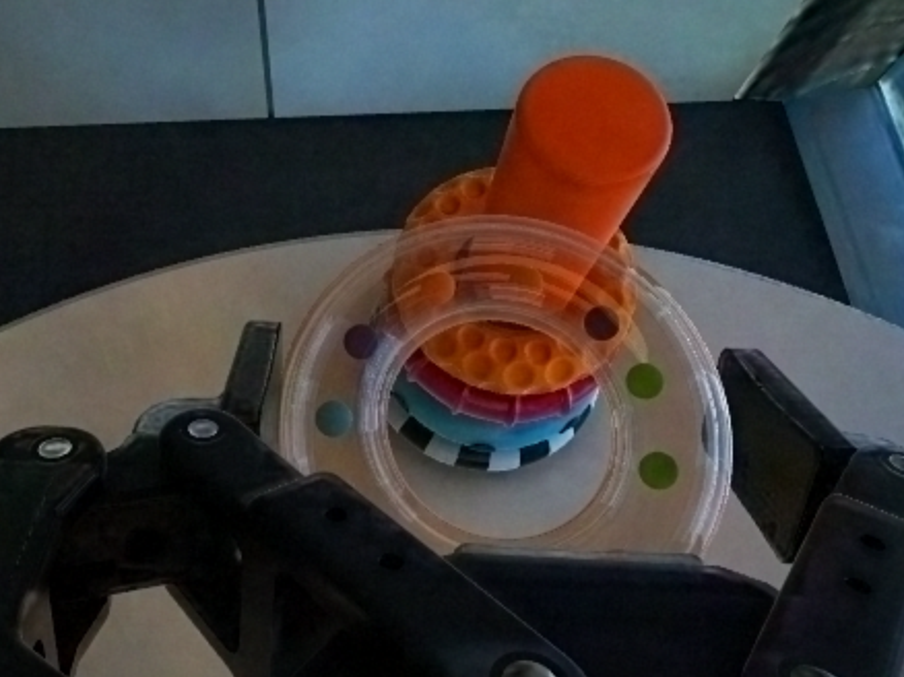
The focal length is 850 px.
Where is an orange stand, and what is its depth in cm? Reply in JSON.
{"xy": [576, 143], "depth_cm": 21.1}
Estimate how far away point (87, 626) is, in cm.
11.2
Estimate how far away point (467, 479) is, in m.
0.373
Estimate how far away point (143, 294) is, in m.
0.401
